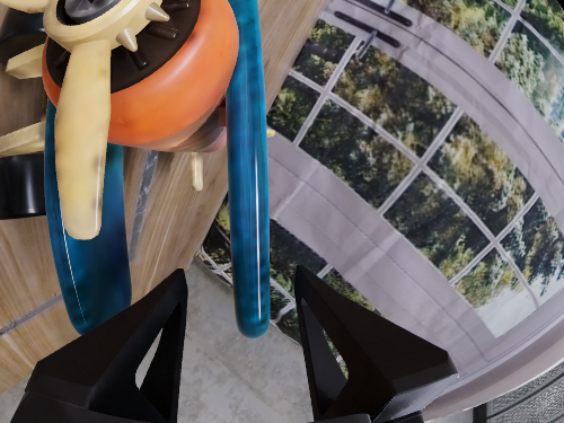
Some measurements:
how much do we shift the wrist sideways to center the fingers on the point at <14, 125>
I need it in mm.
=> 178mm left
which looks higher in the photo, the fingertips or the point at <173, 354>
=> the fingertips
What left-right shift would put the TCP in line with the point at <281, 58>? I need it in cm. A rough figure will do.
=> 7cm right
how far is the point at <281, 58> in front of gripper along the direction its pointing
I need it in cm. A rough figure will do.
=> 37cm
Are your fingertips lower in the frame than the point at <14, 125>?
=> yes
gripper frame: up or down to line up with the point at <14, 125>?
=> up
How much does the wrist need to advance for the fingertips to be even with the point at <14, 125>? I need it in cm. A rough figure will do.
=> 8cm
